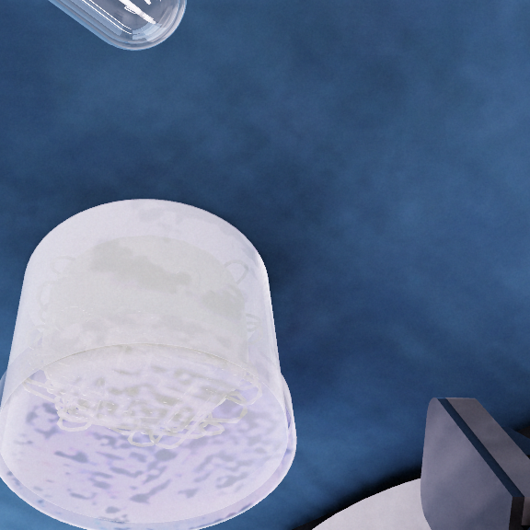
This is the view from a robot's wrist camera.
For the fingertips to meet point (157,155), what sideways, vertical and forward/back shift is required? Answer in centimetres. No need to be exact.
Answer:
Left by 0 cm, up by 5 cm, forward by 4 cm
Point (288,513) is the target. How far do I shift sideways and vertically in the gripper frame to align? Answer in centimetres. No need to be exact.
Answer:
Right by 3 cm, down by 7 cm
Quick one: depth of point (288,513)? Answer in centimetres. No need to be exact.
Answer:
27 cm
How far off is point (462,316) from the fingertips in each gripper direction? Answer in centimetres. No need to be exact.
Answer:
Right by 7 cm, up by 0 cm, forward by 6 cm
